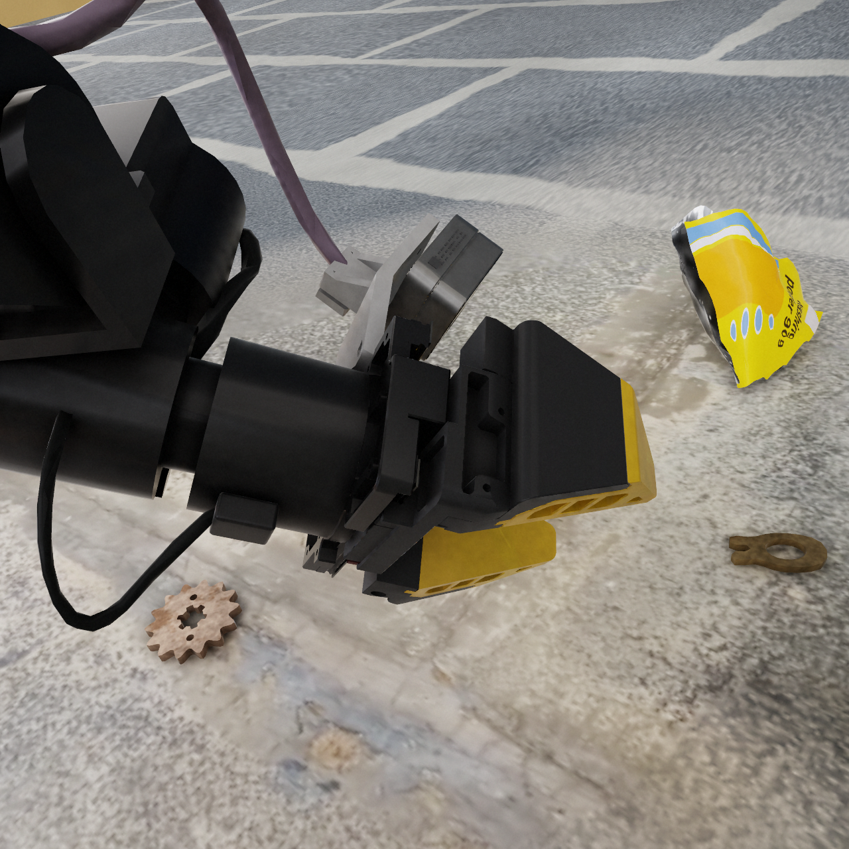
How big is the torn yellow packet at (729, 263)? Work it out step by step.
Real size: about 14.7 cm
Edges: (697, 207), (787, 362)
Size in pixels = sqrt((787 - 697)^2 + (362 - 207)^2) = 179 px
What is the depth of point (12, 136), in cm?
14.2
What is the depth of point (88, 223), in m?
0.161
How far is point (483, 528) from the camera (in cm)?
20.7
